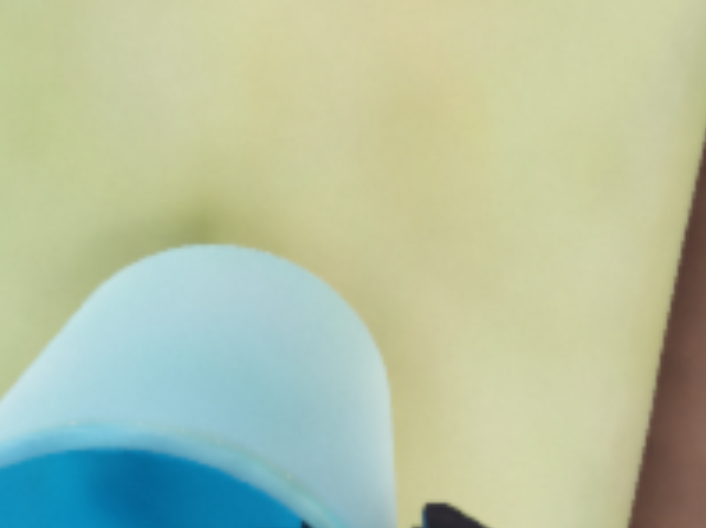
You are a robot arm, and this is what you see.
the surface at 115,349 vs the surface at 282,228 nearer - The surface at 115,349
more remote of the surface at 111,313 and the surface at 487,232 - The surface at 487,232
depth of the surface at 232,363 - 17.4 cm
